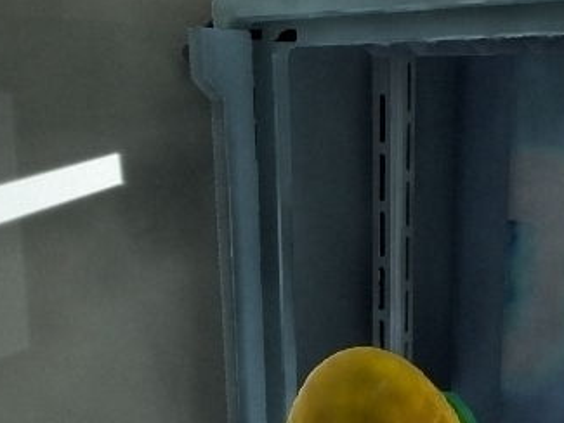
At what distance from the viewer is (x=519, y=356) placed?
0.385m

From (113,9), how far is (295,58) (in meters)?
0.065

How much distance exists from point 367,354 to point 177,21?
20.3 cm

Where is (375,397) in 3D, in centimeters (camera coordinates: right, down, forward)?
(1.5, 3.0, 11.3)

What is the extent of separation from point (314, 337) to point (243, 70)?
0.366 ft

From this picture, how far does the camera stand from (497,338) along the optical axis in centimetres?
39.4

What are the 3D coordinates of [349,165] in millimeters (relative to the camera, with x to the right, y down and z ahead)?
(29, -19, 304)

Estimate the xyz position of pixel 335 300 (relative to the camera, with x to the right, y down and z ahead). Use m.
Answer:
(0.023, 0.038, 0.305)

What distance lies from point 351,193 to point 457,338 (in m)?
0.149

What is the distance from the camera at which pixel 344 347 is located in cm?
31.5

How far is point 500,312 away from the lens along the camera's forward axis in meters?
0.390

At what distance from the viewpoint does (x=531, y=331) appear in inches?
14.90

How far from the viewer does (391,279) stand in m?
0.313

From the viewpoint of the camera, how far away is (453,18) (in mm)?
215

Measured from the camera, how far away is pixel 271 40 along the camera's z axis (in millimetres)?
257

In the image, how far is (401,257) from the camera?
0.313 m
